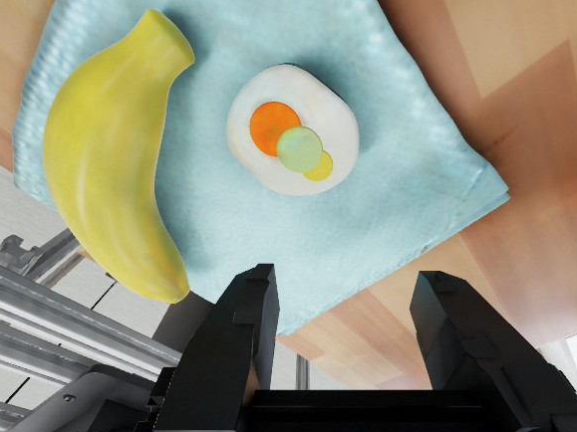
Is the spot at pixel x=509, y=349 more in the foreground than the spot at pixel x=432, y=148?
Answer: Yep
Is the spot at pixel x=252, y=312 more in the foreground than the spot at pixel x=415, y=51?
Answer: Yep
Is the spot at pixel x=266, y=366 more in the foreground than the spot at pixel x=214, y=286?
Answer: Yep
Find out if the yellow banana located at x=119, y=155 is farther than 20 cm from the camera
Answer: Nope
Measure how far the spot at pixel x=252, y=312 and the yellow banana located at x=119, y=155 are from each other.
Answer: 5.9 cm or so.
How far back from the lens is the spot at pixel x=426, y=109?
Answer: The camera is 8.8 cm from the spot at pixel x=426, y=109.
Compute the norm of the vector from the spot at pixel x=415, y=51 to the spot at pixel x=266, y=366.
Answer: ~11.3 cm
